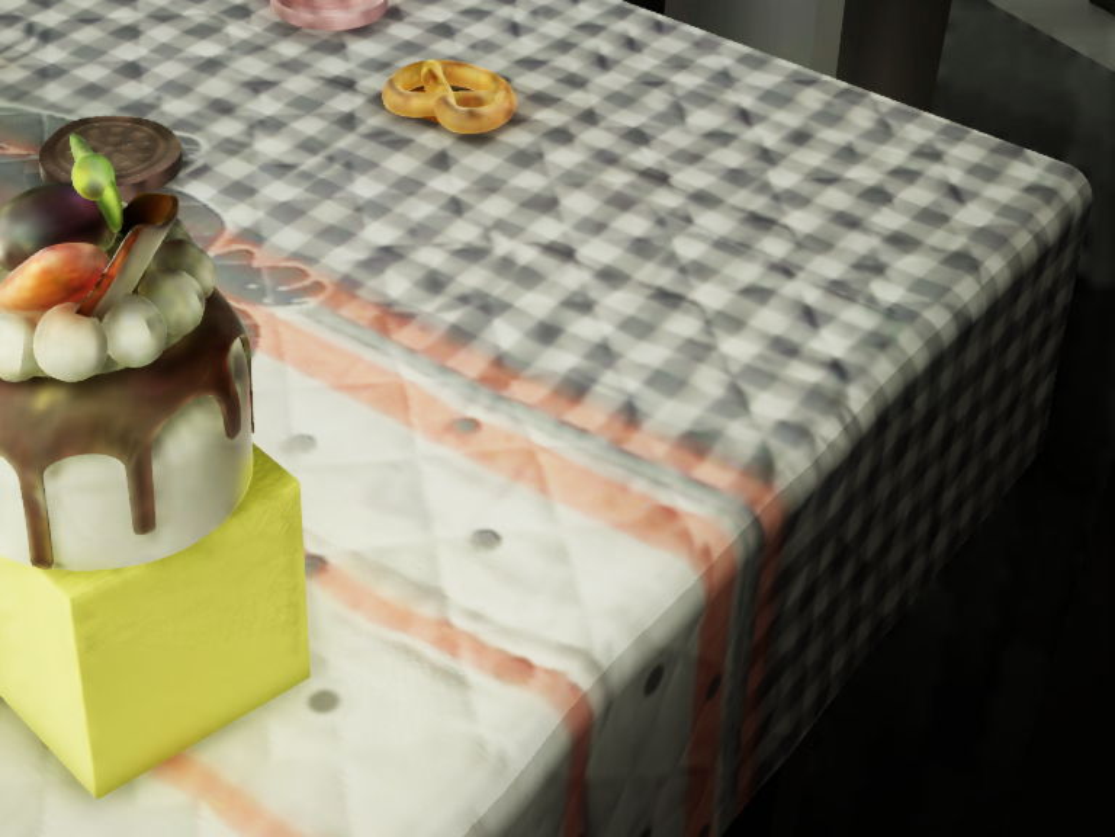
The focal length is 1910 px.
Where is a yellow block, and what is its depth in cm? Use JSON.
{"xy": [121, 651], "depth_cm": 41.0}
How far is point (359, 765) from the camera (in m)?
0.440
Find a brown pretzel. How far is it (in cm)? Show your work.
Location: (476, 105)
Opposite edges: (390, 75), (512, 113)
Size in pixels = √((512 − 390)² + (113 − 75)²) = 128 px
True size ≈ 4.7 cm
Distance = focal length × true size ÷ size in pixels = 1910 × 4.7 ÷ 128 = 70.1 cm
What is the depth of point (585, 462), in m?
0.528
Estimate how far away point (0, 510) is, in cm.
39.1
